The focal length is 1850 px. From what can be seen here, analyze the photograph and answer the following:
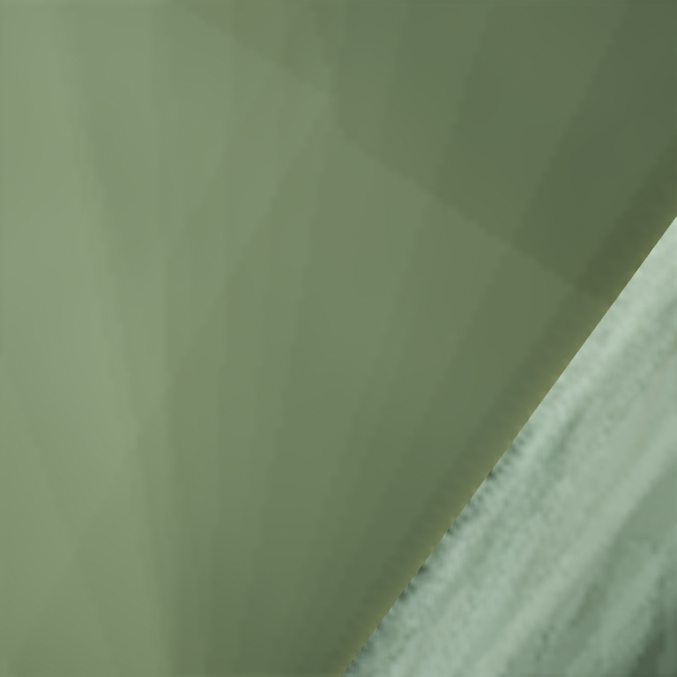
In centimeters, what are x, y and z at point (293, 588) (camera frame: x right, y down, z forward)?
(-5.4, 29.5, 218.1)

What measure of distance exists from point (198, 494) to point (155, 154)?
16.88 inches

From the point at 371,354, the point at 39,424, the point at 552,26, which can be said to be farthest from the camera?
the point at 39,424

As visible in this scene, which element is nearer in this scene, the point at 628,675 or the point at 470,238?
the point at 628,675

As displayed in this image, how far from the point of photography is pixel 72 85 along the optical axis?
6.358 ft

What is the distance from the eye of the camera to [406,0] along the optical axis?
1781 millimetres

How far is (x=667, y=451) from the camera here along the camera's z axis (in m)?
1.191

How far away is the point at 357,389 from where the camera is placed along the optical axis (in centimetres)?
201.6

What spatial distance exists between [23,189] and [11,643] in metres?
0.656

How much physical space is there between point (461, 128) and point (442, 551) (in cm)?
47.1

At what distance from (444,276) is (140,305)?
357 mm

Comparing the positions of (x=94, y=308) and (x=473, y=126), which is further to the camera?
(x=94, y=308)

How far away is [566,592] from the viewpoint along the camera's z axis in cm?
123.3

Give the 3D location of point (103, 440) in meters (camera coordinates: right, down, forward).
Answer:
(-0.274, 0.119, 2.158)

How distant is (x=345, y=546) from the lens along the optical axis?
212.7 cm

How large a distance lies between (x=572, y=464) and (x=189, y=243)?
0.624 m

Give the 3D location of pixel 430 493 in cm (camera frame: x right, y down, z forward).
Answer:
(10.2, 17.2, 205.5)

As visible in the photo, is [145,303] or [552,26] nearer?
[552,26]

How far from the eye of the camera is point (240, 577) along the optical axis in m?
2.197

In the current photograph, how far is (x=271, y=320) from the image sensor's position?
2.006m

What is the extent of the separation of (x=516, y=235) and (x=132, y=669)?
2.686 feet

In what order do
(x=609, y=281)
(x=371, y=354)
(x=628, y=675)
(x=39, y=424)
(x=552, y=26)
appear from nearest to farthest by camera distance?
1. (x=628, y=675)
2. (x=552, y=26)
3. (x=609, y=281)
4. (x=371, y=354)
5. (x=39, y=424)

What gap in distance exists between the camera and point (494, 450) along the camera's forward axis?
2002 millimetres
